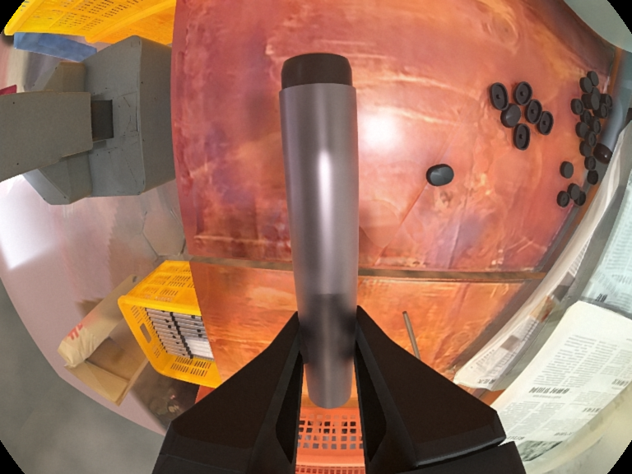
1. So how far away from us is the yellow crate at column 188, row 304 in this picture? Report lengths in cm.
Somewhere near 75.9 centimeters.
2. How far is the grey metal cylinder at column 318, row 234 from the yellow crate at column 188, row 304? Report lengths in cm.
I get 83.5 centimeters.
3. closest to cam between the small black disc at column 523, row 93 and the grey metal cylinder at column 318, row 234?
Should be the grey metal cylinder.
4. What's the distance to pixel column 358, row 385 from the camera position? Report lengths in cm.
Pixel column 358, row 385 sits about 8.8 centimeters away.
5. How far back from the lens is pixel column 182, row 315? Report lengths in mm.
843 millimeters or so.
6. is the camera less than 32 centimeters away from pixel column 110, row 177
Nope.
